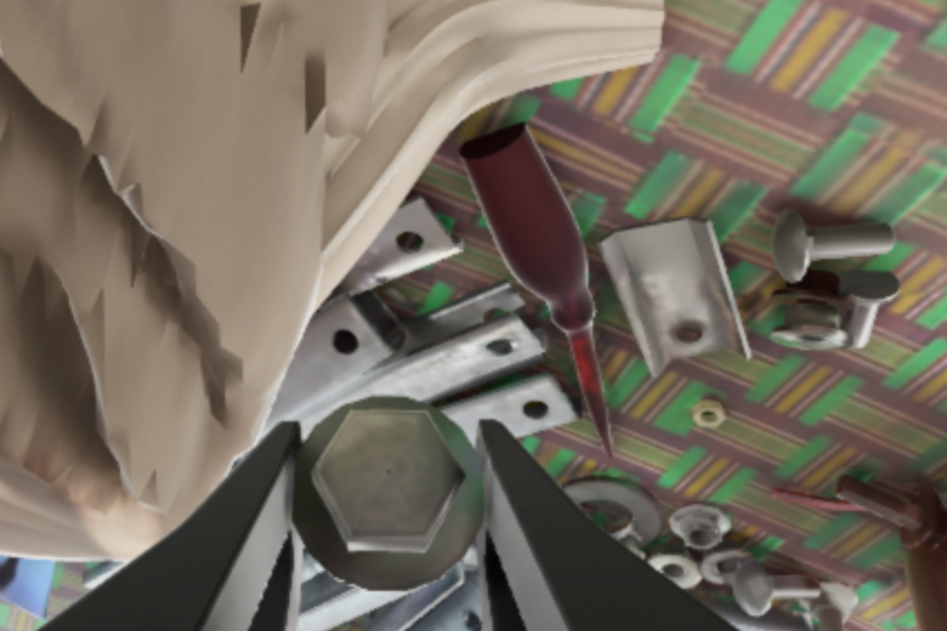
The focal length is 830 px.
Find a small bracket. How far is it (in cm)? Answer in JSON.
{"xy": [676, 282], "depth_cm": 30.6}
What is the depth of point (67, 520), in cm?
15.7
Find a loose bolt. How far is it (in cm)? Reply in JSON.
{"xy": [780, 587], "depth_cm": 38.4}
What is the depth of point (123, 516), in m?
0.15
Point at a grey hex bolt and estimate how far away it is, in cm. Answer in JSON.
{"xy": [406, 482], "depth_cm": 9.6}
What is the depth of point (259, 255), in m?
0.17
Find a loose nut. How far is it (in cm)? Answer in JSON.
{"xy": [709, 565], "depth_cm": 39.0}
